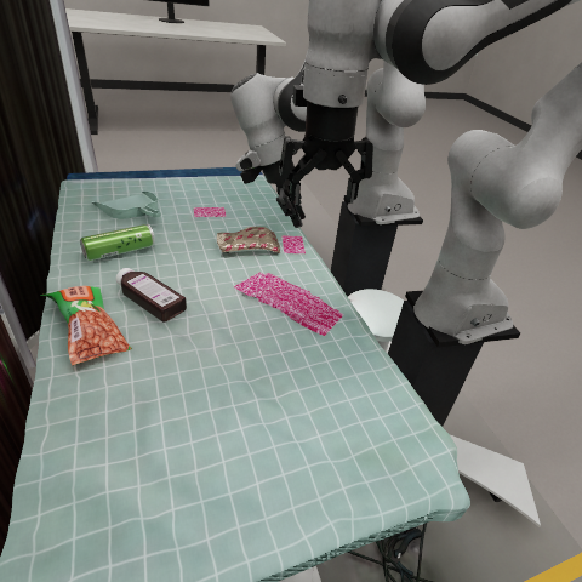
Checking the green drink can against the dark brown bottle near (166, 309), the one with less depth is the dark brown bottle.
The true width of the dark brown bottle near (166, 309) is 0.065 m.
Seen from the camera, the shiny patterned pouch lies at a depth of 1.093 m.
